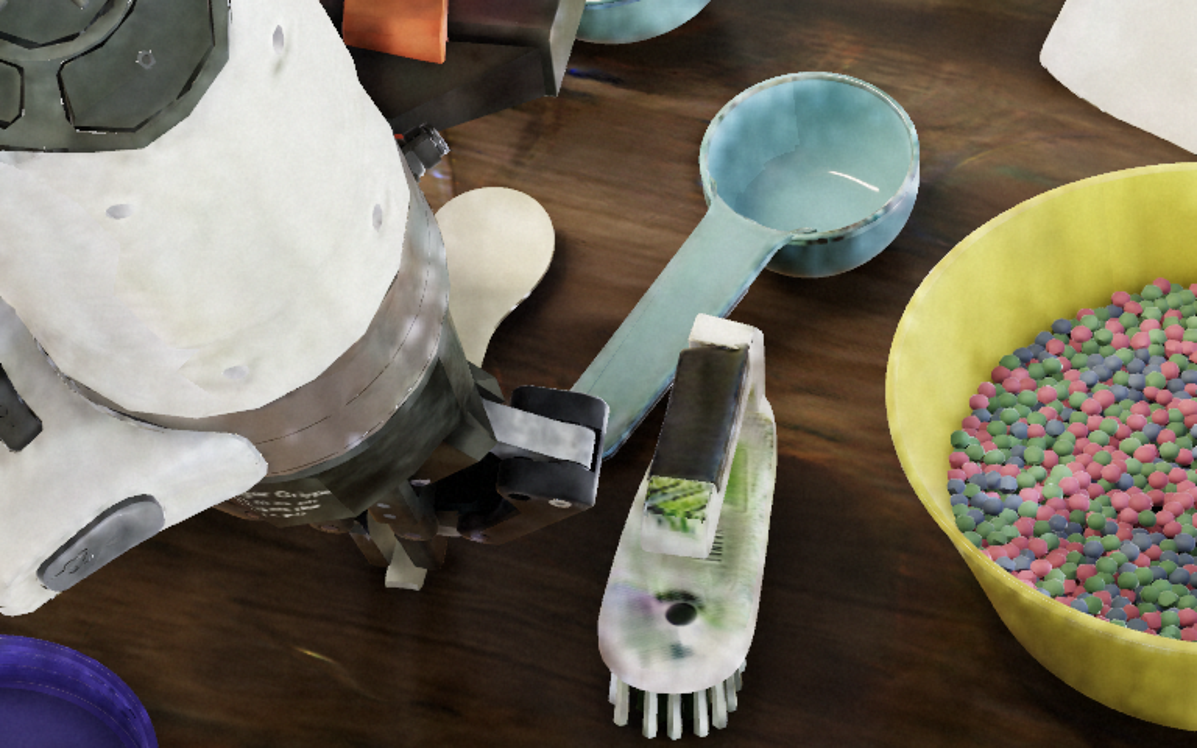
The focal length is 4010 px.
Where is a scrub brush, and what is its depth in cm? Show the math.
Pixel: (677, 649)
Edge pixels: (651, 738), (743, 324)
Apparent span = sqrt((743 - 651)^2 + (738 - 324)^2) = 424 px
True span ≈ 10.9 cm
Depth = focal length * true span / apparent span = 4010 * 10.9 / 424 = 103.1 cm
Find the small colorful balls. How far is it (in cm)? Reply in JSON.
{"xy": [1149, 368], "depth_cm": 105.6}
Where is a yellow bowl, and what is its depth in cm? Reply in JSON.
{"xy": [1130, 220], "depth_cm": 106.8}
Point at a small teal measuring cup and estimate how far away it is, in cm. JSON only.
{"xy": [842, 173], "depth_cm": 115.4}
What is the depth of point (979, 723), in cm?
101.5
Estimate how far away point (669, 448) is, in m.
1.000
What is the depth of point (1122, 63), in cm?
119.6
